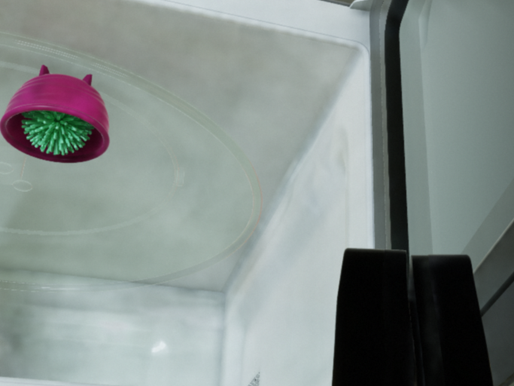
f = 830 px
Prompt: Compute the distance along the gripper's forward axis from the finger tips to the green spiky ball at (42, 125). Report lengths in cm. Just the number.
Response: 30.3

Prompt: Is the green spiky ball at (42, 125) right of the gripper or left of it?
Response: left

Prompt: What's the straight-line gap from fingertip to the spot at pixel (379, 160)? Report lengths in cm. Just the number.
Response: 33.7

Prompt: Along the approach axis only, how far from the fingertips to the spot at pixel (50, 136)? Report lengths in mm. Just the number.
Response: 304

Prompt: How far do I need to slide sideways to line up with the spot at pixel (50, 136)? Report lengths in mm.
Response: left by 187

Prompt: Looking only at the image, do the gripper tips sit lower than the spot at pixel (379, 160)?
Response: yes

